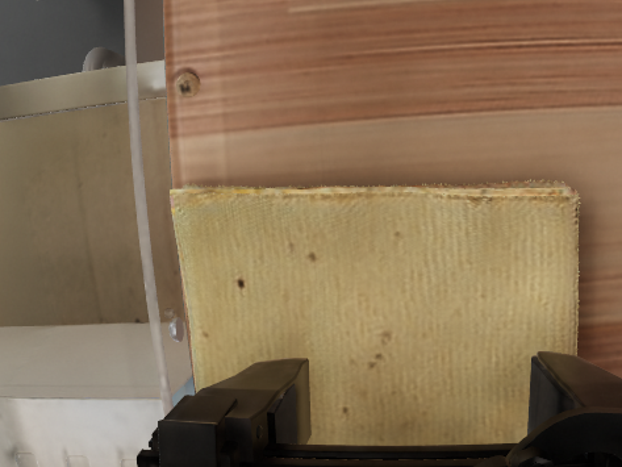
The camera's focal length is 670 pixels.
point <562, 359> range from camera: 138 millimeters
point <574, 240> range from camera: 158 millimeters
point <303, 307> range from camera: 172 millimeters
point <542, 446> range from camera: 93 millimeters
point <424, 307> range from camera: 167 millimeters
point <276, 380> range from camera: 135 millimeters
